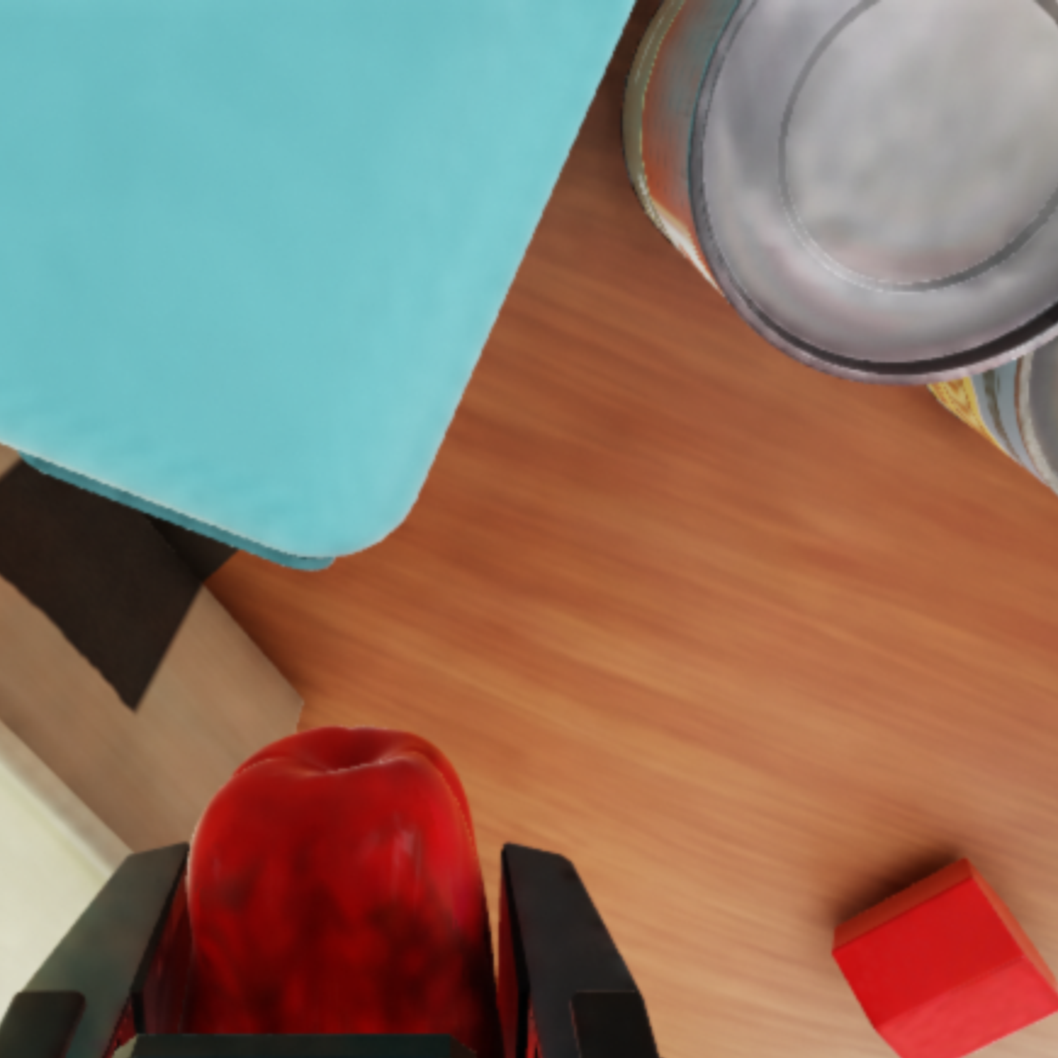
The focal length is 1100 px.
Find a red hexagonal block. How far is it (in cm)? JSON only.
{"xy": [957, 942], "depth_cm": 27.3}
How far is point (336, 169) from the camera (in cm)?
9.8
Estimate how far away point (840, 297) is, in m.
0.16
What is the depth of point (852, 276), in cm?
15.6
